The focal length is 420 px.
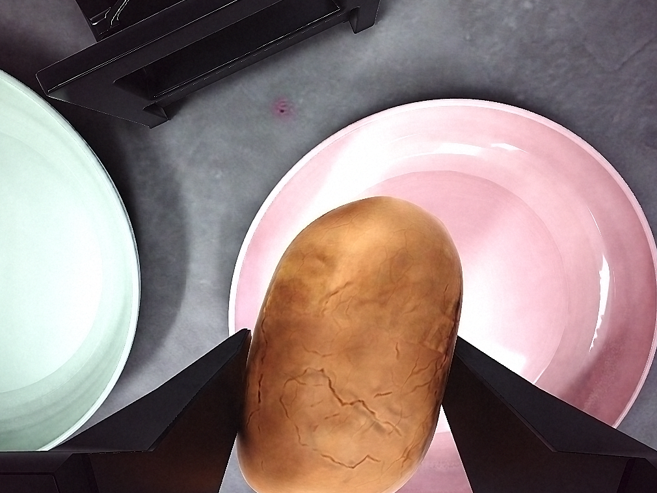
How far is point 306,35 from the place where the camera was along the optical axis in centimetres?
18.8

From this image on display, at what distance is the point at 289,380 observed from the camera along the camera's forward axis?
9.2 cm

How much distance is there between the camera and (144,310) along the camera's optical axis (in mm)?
216

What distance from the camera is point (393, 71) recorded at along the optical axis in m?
0.198

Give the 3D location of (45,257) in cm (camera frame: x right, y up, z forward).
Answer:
(-14.0, -0.5, 20.6)

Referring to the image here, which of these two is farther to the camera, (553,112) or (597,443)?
(553,112)

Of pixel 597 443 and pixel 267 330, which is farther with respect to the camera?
pixel 267 330

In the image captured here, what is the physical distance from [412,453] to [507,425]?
2.5 centimetres

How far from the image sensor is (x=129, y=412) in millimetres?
78

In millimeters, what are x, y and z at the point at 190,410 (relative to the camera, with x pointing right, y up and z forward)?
(-26, -31, 80)

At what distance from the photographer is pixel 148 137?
20.2 centimetres

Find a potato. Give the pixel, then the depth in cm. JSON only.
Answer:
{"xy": [359, 261], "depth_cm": 9.1}

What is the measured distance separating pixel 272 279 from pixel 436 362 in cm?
4.3

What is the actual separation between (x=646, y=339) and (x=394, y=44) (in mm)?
180

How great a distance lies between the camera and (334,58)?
19.7 centimetres

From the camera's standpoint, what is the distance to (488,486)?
0.288 feet

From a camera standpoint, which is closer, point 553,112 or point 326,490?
point 326,490

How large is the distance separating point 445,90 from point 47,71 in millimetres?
160
